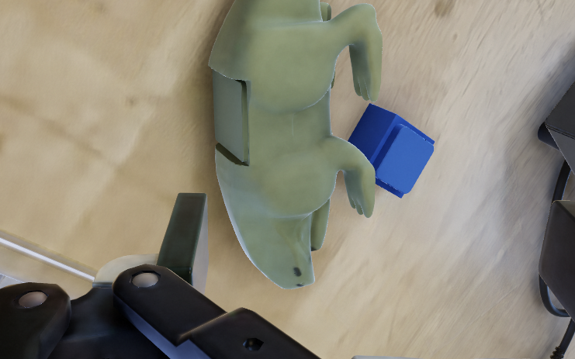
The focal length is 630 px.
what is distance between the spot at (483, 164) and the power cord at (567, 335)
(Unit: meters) 0.184 m.
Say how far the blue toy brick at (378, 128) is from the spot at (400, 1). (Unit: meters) 0.058 m.
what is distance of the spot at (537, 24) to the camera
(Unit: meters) 0.342 m.
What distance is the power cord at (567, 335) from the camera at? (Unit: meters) 0.463 m.
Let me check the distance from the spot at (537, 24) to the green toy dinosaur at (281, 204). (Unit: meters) 0.195 m.
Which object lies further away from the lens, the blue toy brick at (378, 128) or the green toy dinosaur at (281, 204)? The blue toy brick.
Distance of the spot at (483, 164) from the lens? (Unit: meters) 0.361 m.
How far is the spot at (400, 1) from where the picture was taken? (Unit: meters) 0.286 m.
